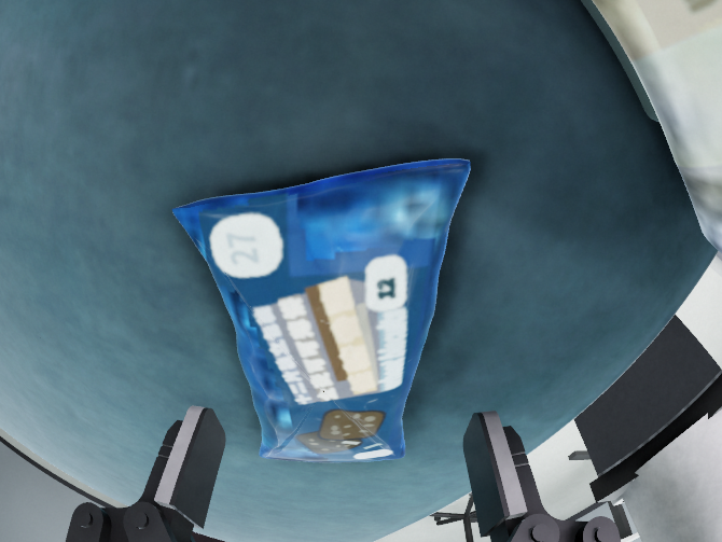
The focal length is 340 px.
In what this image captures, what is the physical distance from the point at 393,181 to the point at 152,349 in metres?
0.11

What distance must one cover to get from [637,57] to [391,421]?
0.390 feet

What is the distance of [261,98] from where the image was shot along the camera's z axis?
0.07m

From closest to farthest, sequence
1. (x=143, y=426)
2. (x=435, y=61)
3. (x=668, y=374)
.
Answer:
1. (x=435, y=61)
2. (x=143, y=426)
3. (x=668, y=374)

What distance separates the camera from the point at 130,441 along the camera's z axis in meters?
0.16

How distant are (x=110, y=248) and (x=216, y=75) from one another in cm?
6.6

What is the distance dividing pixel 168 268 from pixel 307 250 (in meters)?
0.06

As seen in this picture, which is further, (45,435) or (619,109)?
(45,435)

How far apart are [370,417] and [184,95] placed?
0.11 m

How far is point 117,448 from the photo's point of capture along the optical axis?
0.568ft

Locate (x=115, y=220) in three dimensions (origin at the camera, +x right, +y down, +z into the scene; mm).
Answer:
(-76, -16, 84)

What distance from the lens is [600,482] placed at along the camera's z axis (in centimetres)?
20.4

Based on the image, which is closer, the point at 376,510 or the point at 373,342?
the point at 373,342

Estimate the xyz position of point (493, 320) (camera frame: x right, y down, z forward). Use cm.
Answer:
(4.3, 1.6, 10.3)

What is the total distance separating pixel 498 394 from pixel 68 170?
0.18 meters

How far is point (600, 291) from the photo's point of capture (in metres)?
0.10

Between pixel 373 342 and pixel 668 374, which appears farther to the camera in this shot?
pixel 668 374

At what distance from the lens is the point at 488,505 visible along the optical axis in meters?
0.07

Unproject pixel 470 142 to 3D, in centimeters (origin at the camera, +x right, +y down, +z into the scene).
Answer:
(2.6, -3.1, 7.4)

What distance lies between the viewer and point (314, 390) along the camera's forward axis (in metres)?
0.09

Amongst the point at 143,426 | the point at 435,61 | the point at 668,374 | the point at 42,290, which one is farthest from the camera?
the point at 668,374

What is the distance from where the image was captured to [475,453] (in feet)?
0.30

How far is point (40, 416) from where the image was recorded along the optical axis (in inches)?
6.71
